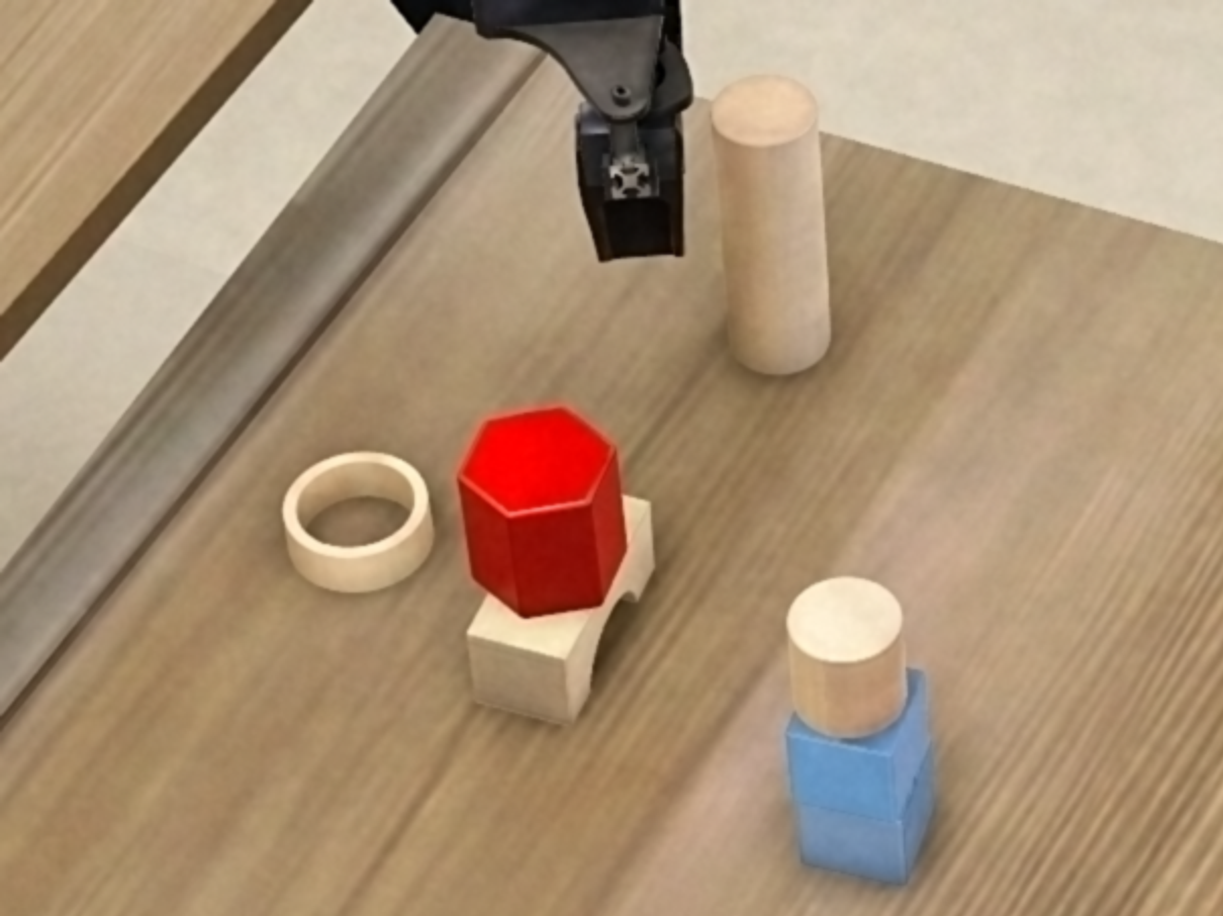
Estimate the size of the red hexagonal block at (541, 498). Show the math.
Actual span ≈ 5.3 cm
Edge pixels: (529, 412), (558, 612)
Apparent span = √((558 - 529)² + (612 - 412)²) = 202 px
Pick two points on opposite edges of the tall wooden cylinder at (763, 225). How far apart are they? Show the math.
Actual span ≈ 2.9 cm
Edge pixels: (719, 229), (824, 221)
Apparent span = √((824 - 719)² + (229 - 221)²) = 105 px
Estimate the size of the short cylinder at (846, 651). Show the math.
Actual span ≈ 4.0 cm
Edge pixels: (842, 576), (852, 737)
Apparent span = √((852 - 842)² + (737 - 576)²) = 161 px
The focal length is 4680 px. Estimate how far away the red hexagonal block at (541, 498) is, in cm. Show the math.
Depth = focal length · actual span / apparent span = 4680 · 5.3 / 202 = 122.8 cm
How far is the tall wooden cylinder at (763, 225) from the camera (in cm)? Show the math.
Depth = focal length · actual span / apparent span = 4680 · 2.9 / 105 = 129.3 cm
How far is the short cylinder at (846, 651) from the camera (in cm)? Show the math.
Depth = focal length · actual span / apparent span = 4680 · 4.0 / 161 = 116.3 cm
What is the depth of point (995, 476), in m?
1.301
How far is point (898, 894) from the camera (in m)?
1.201
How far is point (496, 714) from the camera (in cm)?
125.0
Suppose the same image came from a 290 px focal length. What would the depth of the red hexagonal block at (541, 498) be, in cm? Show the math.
Depth = focal length · actual span / apparent span = 290 · 5.3 / 202 = 7.6 cm
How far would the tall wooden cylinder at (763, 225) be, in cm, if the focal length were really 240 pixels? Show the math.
Depth = focal length · actual span / apparent span = 240 · 2.9 / 105 = 6.6 cm
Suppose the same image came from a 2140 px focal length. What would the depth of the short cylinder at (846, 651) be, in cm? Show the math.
Depth = focal length · actual span / apparent span = 2140 · 4.0 / 161 = 53.2 cm
